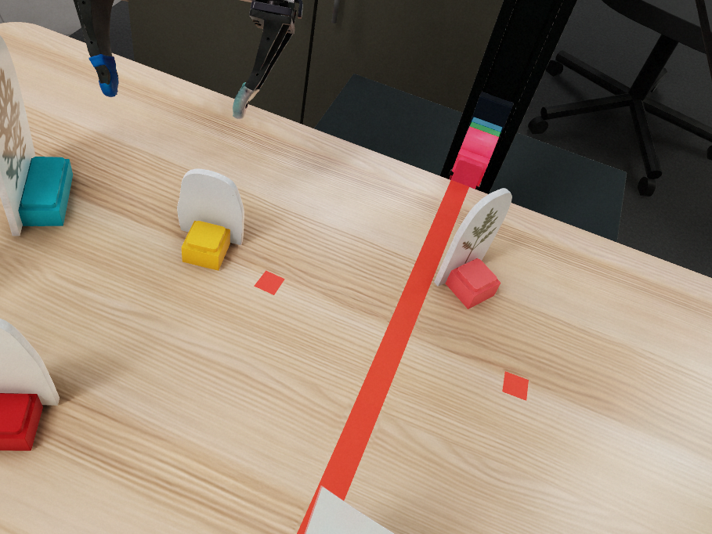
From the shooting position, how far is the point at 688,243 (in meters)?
1.79

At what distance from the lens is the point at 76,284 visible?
0.51 m

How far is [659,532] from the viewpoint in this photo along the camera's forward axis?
462 millimetres

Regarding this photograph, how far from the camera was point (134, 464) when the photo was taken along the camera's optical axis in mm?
431

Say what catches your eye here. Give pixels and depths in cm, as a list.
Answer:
- branched leaf white card [36,198]: 53.0 cm

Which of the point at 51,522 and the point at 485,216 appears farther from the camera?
the point at 485,216

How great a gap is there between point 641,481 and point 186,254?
0.40m

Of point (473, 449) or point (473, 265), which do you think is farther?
point (473, 265)

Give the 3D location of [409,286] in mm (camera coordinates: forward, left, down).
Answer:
(566, -47, 17)

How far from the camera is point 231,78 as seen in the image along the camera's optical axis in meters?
1.47

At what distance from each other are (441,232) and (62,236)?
0.34 metres

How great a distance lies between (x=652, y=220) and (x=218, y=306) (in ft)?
5.33

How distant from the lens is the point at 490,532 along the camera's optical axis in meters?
0.44

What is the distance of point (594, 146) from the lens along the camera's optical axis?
6.591 feet

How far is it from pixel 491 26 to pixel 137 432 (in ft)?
3.22

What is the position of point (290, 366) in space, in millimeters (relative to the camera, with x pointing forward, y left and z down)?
(497, 51, 77)

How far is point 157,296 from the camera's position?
1.698 feet

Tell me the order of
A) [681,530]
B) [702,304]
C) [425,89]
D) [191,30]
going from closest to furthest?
[681,530], [702,304], [425,89], [191,30]
